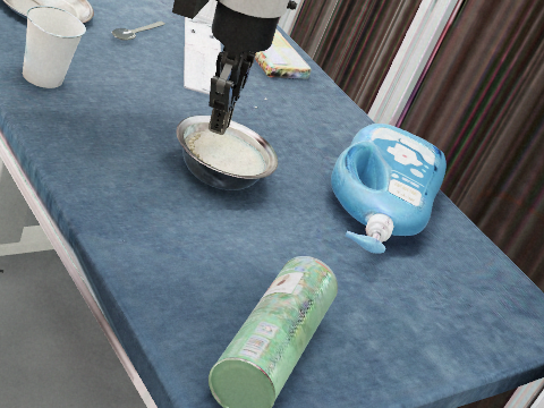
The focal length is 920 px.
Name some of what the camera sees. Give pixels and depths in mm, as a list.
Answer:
- spoon (120, 33): 1399 mm
- bowl (195, 164): 1139 mm
- white cup (56, 24): 1224 mm
- blue pump bottle (400, 179): 1218 mm
- green chips can (251, 380): 849 mm

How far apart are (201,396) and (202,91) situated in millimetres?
583

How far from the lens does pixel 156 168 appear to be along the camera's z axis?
115.3 cm

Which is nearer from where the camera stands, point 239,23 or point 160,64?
point 239,23

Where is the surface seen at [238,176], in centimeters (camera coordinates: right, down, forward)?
(-4.1, -3.4, 112.3)

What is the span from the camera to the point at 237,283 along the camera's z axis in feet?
3.37

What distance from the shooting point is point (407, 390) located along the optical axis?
98.2cm

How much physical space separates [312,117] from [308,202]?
23.4 centimetres

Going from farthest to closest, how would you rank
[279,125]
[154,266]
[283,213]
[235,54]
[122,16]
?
[122,16], [279,125], [283,213], [235,54], [154,266]

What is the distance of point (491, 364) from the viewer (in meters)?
1.07

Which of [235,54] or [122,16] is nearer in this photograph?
[235,54]

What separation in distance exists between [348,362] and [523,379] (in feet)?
0.82

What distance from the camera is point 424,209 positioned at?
1.19 m

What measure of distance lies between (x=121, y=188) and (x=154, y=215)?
0.06 metres

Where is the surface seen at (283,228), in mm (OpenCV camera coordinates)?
(15, 30, 1144)

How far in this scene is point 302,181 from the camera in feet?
4.09

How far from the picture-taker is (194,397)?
34.33 inches

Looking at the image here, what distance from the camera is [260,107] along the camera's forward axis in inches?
54.09
